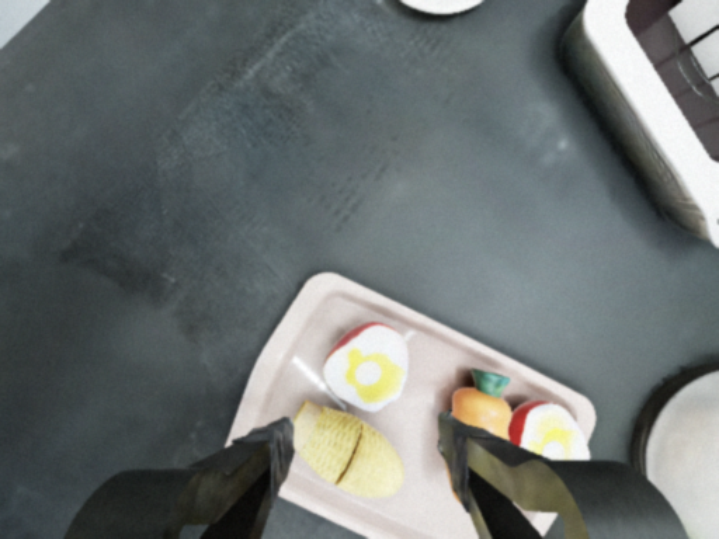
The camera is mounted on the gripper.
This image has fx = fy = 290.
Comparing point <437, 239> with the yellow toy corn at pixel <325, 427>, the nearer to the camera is the yellow toy corn at pixel <325, 427>.
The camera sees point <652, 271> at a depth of 20.3cm.
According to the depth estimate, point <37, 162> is 19.2cm from the camera.
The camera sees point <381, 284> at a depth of 19.9cm.
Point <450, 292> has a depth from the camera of 20.1cm.
